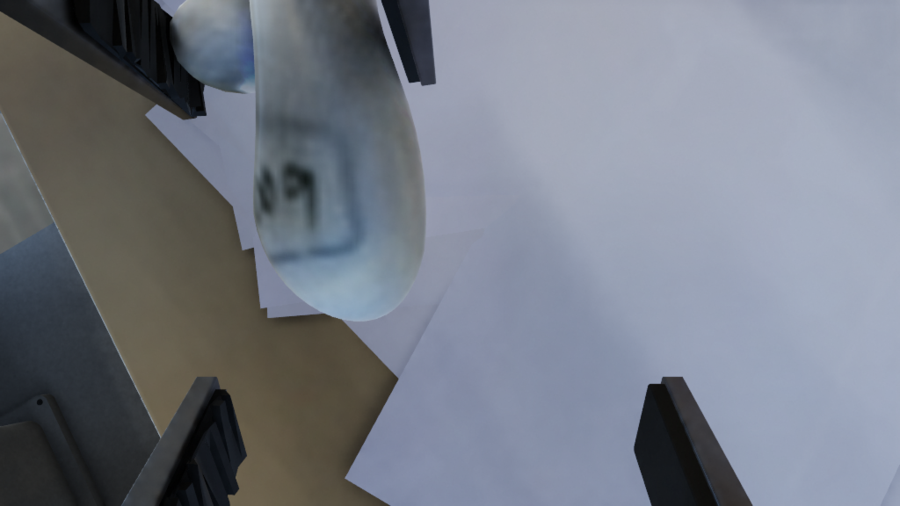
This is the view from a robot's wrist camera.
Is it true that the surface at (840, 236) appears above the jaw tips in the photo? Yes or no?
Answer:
Yes
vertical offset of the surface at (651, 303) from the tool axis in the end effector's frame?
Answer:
Down by 73 millimeters
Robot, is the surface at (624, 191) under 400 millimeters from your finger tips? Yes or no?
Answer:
Yes
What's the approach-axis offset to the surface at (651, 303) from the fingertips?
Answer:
Roughly 139 millimeters
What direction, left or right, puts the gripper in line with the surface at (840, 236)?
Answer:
Right
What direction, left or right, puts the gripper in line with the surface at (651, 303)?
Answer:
Right
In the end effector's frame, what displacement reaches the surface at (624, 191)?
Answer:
Right by 84 millimeters; down by 33 millimeters; forward by 172 millimeters
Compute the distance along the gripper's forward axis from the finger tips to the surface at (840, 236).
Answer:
Roughly 153 millimeters
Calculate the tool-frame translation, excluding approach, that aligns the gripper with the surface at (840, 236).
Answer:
Right by 179 millimeters; down by 47 millimeters
